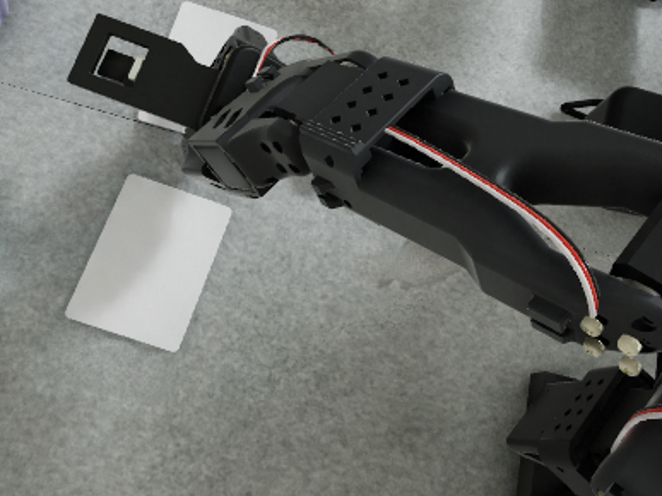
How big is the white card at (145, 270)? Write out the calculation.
Actual span ≈ 8.7 cm
Edge pixels: (120, 335), (177, 188)
Apparent span = sqrt((177 - 120)^2 + (335 - 188)^2) = 158 px
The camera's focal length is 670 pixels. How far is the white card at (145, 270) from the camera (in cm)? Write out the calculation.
Depth = focal length * actual span / apparent span = 670 * 8.7 / 158 = 36.9 cm
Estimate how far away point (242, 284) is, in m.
0.38
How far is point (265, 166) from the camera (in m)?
0.26
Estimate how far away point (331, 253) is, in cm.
39.4
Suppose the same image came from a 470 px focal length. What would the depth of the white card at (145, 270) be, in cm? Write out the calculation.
Depth = focal length * actual span / apparent span = 470 * 8.7 / 158 = 25.9 cm
